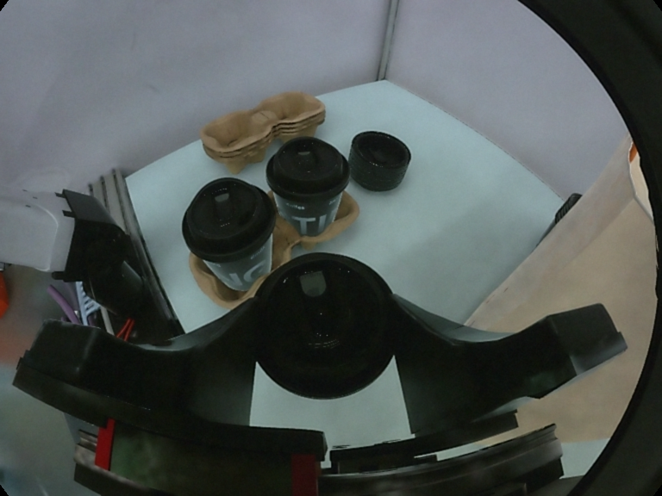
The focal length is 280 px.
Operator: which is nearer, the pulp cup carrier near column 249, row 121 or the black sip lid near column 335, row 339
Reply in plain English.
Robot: When the pulp cup carrier near column 249, row 121 and the black sip lid near column 335, row 339 are compared by distance to the camera, the closer is the black sip lid.
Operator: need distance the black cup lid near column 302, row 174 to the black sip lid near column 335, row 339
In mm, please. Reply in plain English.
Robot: The direct distance between the black cup lid near column 302, row 174 and the black sip lid near column 335, row 339 works out to 176 mm.
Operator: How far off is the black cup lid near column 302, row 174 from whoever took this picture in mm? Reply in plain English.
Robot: The depth at the black cup lid near column 302, row 174 is 265 mm.
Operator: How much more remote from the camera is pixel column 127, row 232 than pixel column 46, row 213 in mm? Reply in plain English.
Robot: The extra depth of pixel column 127, row 232 over pixel column 46, row 213 is 214 mm.
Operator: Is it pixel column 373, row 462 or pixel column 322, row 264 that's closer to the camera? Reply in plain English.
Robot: In the comparison between pixel column 373, row 462 and pixel column 322, row 264, the closer to the camera is pixel column 373, row 462.
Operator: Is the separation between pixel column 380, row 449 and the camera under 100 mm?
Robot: yes
